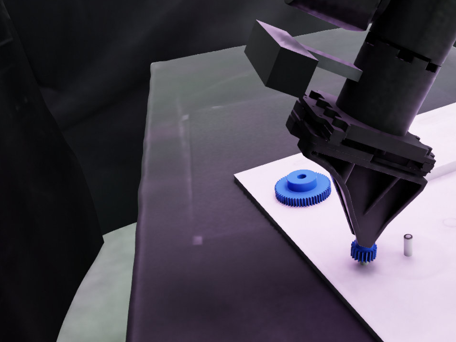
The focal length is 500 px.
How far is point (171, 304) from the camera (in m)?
0.428
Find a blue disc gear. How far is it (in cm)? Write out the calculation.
Location: (303, 182)
Endpoints: (274, 188), (331, 188)
Size in the image = 331 - 274 = 57 px
Physical size: about 6.2 cm
Distance from the camera = focal length * physical size / size in the image = 500 * 6.2 / 57 = 54.4 cm
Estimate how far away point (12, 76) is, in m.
1.403
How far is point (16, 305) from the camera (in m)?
1.248
